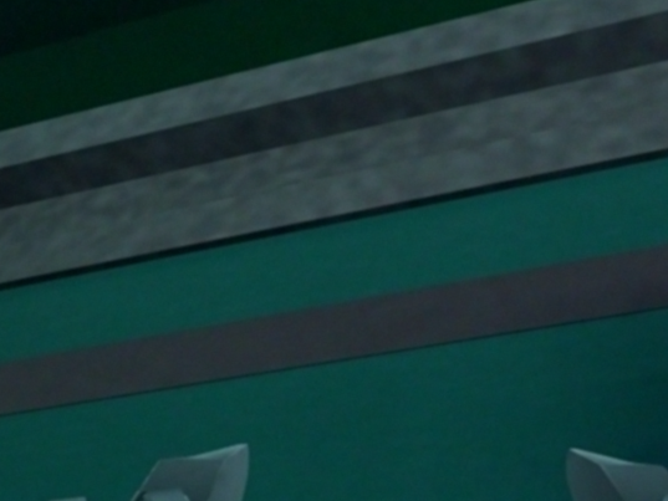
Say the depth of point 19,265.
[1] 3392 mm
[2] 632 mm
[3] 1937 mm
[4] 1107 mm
[2]
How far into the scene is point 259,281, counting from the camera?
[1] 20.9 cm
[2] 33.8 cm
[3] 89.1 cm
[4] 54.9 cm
[4]
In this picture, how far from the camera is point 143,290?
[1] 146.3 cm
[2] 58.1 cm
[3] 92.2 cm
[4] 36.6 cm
[2]
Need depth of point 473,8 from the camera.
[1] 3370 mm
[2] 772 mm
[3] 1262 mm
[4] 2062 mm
[4]
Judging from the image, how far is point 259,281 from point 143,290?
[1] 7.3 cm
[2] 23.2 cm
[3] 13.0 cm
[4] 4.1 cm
[1]
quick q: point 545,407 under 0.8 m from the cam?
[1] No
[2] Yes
[2]
